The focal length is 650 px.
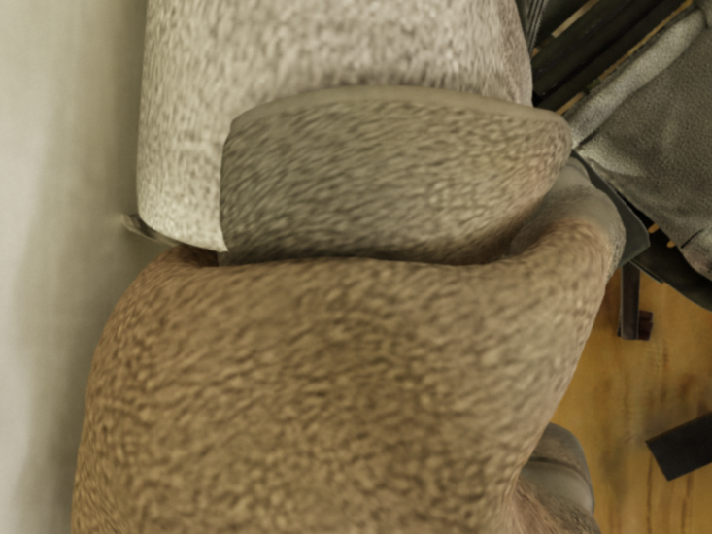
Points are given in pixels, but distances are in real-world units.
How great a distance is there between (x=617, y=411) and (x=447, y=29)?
1.210 metres

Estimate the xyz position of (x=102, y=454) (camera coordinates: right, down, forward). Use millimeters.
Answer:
(-52, 39, 132)

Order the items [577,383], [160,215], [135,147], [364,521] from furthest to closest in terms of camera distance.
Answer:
[577,383] → [135,147] → [160,215] → [364,521]

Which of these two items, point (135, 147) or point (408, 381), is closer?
point (408, 381)

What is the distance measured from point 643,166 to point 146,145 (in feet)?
2.363

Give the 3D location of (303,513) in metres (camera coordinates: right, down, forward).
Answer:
(-0.010, 0.047, 0.124)

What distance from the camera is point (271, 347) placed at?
12.8 cm

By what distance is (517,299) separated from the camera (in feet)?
0.440

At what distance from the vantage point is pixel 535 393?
137mm

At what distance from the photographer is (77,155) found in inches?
7.00

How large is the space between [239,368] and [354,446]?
1.07 inches

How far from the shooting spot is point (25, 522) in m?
0.165

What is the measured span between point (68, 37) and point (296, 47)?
7.6cm

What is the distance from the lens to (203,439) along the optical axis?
12.7 centimetres

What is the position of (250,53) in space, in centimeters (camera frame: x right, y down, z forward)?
(-2.2, -4.4, 13.5)

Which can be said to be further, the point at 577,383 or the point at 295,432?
the point at 577,383

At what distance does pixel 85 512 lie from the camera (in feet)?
0.483

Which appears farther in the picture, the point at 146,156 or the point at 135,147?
the point at 135,147

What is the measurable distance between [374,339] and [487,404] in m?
0.026

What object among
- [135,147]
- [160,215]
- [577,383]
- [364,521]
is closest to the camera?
[364,521]

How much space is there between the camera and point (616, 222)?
9.25 inches

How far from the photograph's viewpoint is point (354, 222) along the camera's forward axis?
12.9 centimetres

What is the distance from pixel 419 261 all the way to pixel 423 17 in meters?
0.052
